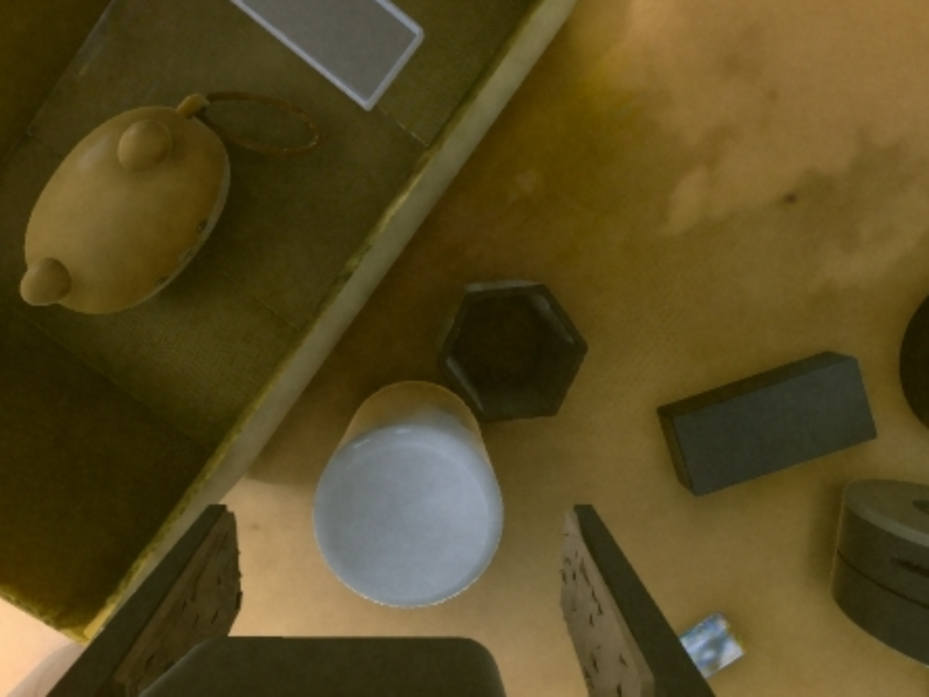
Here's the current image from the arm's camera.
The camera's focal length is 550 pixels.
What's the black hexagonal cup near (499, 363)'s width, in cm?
4.3 cm wide.
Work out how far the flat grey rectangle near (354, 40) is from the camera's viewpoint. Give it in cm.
The depth is 17.8 cm.
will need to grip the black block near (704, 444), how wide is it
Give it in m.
0.033 m wide.
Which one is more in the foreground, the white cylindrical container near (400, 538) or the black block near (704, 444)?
The white cylindrical container is the nearer one.
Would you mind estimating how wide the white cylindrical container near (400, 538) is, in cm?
It measures about 4.9 cm.
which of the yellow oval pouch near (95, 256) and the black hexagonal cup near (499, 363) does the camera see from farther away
The black hexagonal cup is further away.
